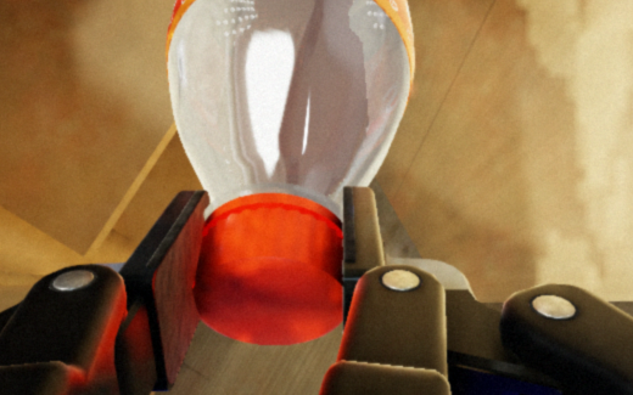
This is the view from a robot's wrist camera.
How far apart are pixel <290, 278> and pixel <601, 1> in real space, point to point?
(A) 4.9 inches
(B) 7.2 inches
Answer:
B
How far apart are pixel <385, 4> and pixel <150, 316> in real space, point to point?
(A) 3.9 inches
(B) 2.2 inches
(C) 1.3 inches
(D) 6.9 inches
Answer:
A
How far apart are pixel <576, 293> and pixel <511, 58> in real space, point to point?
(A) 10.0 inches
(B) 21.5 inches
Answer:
A
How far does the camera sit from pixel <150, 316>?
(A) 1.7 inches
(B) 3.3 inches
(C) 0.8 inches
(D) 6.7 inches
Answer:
B
